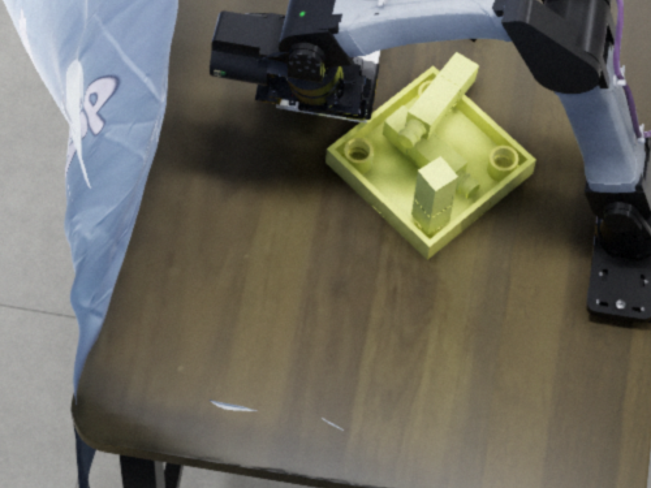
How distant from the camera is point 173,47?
2.52 meters

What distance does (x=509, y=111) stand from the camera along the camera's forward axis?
8.192ft

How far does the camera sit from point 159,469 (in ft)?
8.26

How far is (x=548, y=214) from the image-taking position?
2.44m

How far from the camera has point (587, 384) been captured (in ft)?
7.69

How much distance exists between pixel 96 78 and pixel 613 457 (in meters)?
0.67

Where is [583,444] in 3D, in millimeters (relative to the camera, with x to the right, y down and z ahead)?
(268, 208, 2312)

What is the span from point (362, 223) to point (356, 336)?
0.14 meters

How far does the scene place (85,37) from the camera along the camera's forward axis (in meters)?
2.01

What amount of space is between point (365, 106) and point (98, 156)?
1.024ft

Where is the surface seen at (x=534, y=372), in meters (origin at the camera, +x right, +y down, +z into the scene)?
(0.220, 0.136, 2.348)

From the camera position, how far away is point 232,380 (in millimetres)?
2330

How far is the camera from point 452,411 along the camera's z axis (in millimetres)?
2323

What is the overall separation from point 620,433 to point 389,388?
244 mm

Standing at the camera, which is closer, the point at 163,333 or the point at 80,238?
the point at 80,238

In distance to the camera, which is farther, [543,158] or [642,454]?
[543,158]

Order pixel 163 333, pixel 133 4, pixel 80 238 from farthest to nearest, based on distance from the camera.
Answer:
pixel 163 333
pixel 80 238
pixel 133 4
